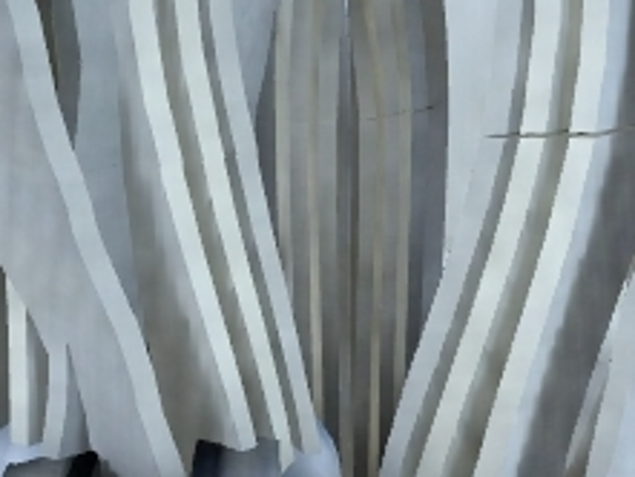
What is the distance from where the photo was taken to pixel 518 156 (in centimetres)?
6.2

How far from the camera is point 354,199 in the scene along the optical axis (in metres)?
0.072

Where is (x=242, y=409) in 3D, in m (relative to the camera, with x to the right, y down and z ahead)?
(-0.005, 0.012, 0.065)

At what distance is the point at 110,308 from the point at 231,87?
1.6 cm

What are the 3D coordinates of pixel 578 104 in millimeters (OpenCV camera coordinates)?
(17, -8, 60)

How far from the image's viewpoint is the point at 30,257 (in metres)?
0.058

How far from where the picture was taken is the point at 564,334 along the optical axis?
67 mm

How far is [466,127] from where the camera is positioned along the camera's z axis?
10.12 inches

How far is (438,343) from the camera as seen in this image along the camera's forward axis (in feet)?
0.223

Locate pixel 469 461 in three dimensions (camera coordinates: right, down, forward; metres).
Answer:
(0.012, 0.018, 0.074)

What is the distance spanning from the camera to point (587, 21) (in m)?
0.058

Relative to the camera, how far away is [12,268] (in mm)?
60

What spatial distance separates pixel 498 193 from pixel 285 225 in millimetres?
17

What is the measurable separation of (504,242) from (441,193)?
15 mm

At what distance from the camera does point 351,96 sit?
6.8 cm
